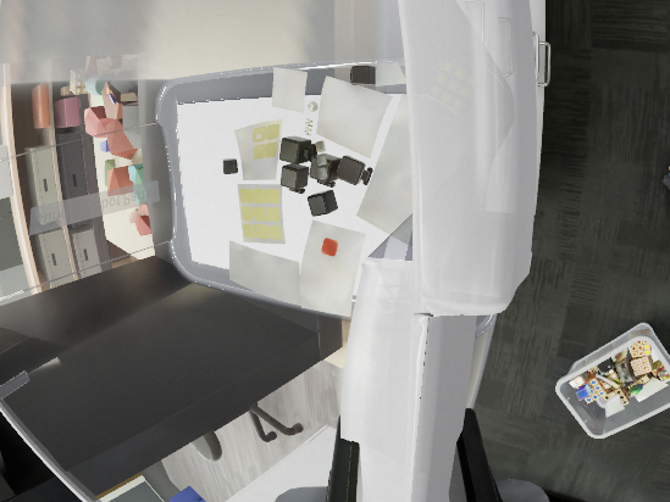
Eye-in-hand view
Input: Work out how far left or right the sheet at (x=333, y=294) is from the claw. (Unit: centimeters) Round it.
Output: 5 centimeters to the left
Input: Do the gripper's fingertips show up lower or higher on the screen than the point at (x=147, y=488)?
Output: higher
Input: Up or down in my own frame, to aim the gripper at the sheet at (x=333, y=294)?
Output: down
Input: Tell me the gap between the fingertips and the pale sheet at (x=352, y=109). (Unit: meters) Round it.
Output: 0.29 meters
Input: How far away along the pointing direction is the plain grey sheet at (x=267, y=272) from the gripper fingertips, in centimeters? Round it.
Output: 31 centimeters
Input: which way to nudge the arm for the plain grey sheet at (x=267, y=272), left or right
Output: left
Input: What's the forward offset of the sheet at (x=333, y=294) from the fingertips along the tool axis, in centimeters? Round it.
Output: 28 centimeters
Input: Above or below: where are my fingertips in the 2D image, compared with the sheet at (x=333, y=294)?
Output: below
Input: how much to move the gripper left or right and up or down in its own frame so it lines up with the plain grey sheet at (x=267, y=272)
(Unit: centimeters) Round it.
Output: 13 centimeters to the left / 7 centimeters down
